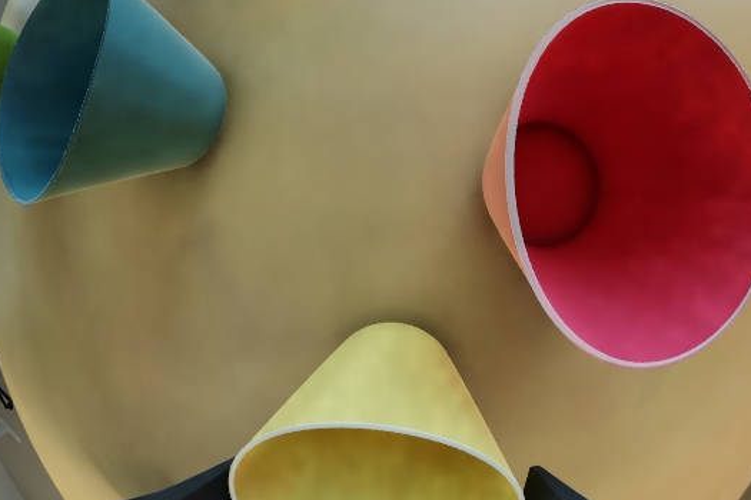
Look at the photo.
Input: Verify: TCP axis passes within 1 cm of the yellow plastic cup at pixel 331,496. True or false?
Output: false
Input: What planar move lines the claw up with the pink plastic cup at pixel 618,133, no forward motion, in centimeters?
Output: right 8.6 cm, up 11.0 cm
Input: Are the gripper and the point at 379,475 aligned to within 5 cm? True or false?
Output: true
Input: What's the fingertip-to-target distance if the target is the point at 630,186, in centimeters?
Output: around 13.7 cm
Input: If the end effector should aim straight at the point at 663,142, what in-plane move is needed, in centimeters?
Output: right 9.2 cm, up 10.6 cm
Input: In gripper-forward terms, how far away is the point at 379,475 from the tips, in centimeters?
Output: around 2.9 cm
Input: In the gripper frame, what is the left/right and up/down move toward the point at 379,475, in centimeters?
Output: left 0.5 cm, down 2.8 cm
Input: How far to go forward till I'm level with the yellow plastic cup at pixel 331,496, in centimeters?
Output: around 1.2 cm
